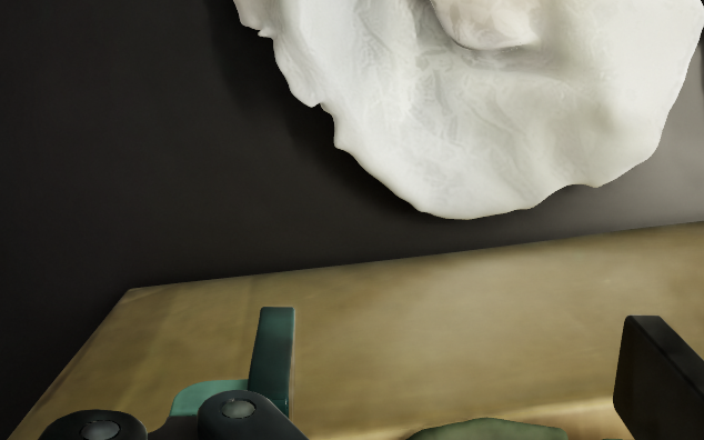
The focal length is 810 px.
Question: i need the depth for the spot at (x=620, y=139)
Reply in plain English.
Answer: 463 mm, roughly.

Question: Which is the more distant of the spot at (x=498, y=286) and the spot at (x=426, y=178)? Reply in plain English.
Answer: Farther: the spot at (x=426, y=178)

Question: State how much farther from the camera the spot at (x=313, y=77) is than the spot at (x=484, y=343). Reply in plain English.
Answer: My estimate is 111 mm.

